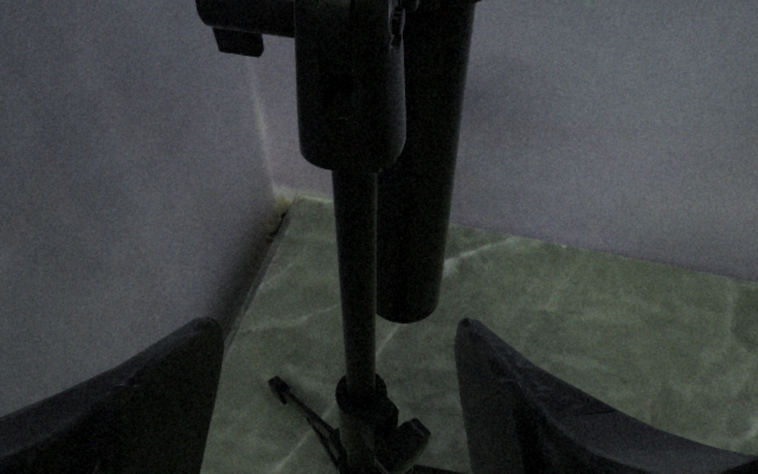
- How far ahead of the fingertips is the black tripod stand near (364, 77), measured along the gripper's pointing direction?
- 0.5 centimeters.
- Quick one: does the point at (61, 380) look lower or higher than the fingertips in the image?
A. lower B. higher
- A.
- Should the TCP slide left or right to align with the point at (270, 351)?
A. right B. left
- B.
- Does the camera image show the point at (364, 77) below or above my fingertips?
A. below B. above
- B.
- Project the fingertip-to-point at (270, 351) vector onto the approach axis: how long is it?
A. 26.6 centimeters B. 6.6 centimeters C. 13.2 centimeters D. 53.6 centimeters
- C.
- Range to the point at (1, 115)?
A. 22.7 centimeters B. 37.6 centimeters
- A.
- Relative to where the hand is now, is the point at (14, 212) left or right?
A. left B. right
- A.
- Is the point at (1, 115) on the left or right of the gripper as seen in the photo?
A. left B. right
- A.
